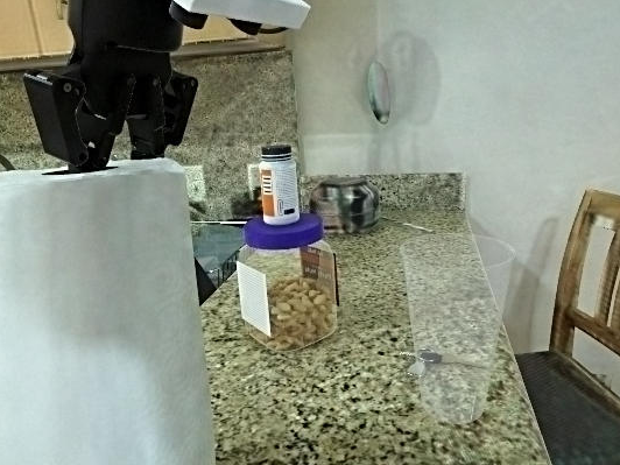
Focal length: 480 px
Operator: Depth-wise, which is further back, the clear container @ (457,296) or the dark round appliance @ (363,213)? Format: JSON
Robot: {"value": "dark round appliance"}
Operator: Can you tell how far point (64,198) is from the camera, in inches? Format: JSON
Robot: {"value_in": 11.2}
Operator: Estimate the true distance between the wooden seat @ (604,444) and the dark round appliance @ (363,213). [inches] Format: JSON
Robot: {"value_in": 26.4}
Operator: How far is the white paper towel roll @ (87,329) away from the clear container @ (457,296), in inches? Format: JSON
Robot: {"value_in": 12.3}
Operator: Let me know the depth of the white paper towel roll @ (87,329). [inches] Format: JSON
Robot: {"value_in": 11.6}
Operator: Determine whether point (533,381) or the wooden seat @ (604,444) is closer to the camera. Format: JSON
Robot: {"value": "wooden seat @ (604,444)"}
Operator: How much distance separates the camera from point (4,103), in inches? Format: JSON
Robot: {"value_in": 61.2}
